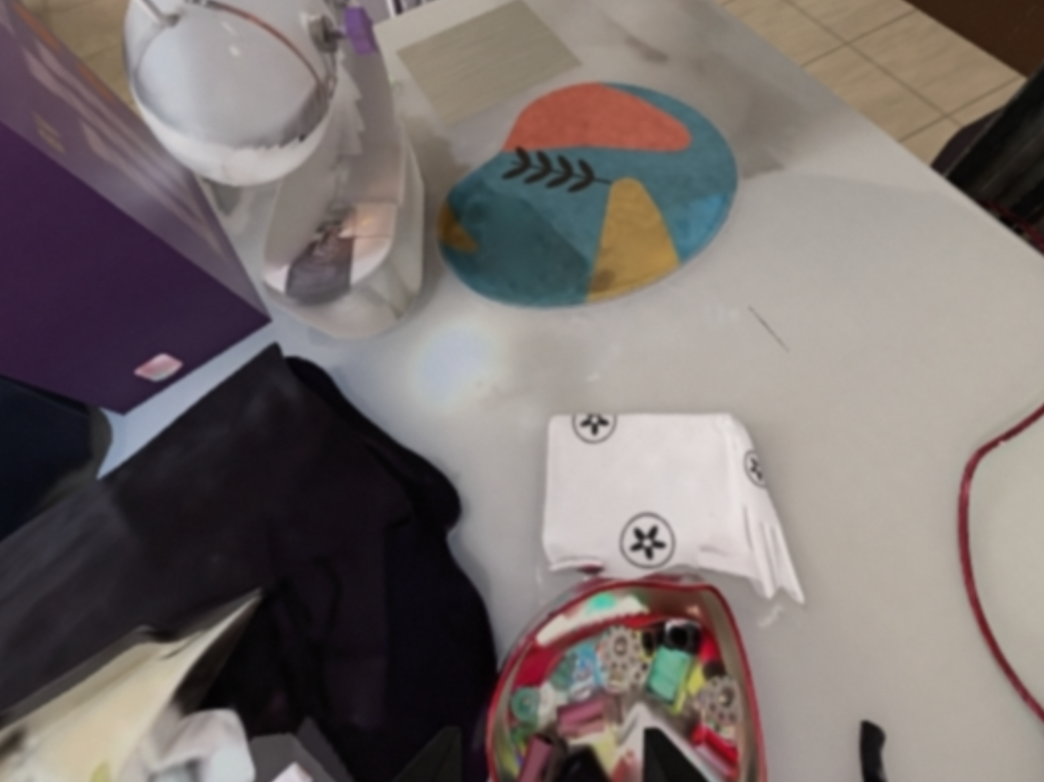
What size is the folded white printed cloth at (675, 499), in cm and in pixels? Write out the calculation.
True size ≈ 12.9 cm
Edges: (544, 489), (772, 508)
Size in pixels = √((772 − 544)² + (508 − 489)²) = 229 px
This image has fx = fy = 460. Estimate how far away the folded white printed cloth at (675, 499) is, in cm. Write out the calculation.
Depth = focal length × true size / size in pixels = 460 × 12.9 / 229 = 25.9 cm
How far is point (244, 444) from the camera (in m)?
0.239
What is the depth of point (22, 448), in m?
0.263
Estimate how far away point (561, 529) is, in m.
0.258
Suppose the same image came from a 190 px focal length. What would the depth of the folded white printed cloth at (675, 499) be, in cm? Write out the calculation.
Depth = focal length × true size / size in pixels = 190 × 12.9 / 229 = 10.7 cm
